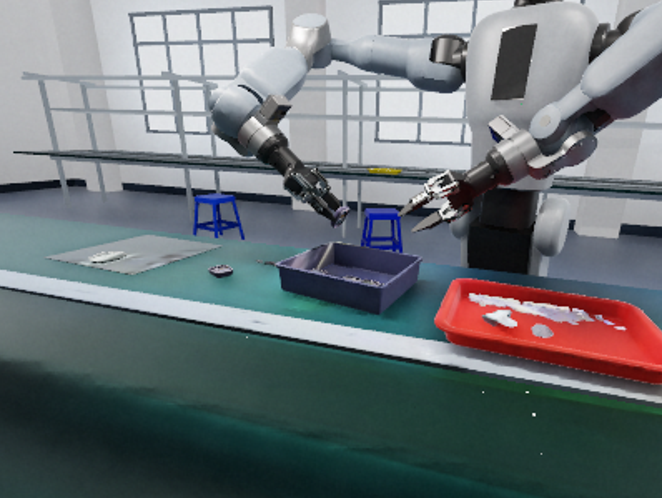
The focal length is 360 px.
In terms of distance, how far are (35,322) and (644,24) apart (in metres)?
0.959

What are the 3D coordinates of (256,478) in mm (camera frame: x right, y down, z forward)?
(-56, 196, 320)

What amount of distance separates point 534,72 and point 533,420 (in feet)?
2.136

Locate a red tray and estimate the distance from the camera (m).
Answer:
(647, 365), 0.360 m

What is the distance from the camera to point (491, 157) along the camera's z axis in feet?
1.856

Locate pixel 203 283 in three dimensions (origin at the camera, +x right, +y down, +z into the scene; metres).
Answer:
(-0.231, 0.070, 0.761)

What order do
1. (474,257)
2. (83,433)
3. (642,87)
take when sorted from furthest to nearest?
(474,257) > (642,87) > (83,433)

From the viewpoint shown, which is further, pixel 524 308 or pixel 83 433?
pixel 524 308

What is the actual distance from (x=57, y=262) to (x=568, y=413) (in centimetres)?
101.9

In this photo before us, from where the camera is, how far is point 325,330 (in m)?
0.543

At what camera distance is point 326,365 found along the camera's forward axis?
0.470 meters

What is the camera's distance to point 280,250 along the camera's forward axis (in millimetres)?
973

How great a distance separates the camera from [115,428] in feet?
1.286

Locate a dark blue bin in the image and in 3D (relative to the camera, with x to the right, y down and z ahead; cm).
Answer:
[298, 273], at (-4.4, 4.6, 67.2)

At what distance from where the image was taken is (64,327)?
604mm

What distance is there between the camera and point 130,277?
2.645 feet

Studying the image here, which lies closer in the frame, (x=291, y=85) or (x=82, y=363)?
(x=82, y=363)

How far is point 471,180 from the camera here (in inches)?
22.93

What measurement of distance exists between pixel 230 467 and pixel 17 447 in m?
0.200
